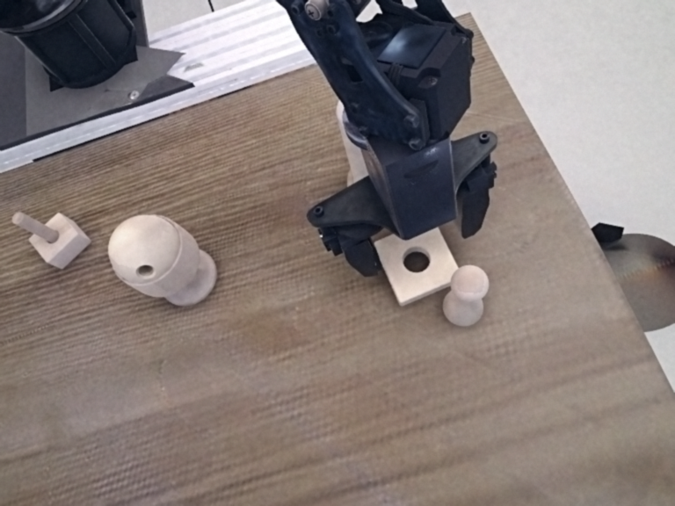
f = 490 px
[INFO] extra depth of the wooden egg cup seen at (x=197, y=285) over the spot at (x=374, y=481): 54 mm
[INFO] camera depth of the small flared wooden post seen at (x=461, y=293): 256 mm
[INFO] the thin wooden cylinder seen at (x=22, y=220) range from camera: 329 mm
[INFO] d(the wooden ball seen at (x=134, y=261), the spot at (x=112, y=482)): 147 mm
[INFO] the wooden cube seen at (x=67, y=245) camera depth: 358 mm
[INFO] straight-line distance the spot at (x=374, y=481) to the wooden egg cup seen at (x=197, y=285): 171 mm
